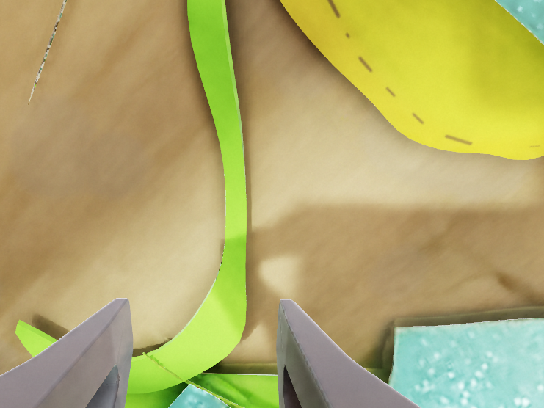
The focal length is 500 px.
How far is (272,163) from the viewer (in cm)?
13.8

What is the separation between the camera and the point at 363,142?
5.42 inches

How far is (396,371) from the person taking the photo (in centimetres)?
15.8

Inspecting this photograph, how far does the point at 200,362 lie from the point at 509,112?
111mm

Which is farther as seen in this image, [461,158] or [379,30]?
[461,158]

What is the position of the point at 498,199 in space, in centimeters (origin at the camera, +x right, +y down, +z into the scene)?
(6.5, -0.1, 15.0)

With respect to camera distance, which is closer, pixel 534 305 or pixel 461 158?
pixel 461 158

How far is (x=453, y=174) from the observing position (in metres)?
0.145

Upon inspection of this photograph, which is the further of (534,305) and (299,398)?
(534,305)

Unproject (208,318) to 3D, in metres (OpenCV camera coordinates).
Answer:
(-0.019, 0.034, 0.149)

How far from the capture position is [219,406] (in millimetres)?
160

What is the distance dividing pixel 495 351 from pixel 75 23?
0.152m

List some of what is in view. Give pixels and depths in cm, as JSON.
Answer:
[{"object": "long green strip", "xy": [223, 298], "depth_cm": 14.9}]

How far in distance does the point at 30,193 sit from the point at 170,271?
0.150ft

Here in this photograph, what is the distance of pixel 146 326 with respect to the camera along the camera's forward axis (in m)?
0.159

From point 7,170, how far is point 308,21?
3.43 inches

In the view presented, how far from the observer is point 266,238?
0.487 feet

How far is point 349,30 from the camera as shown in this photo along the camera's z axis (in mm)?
118
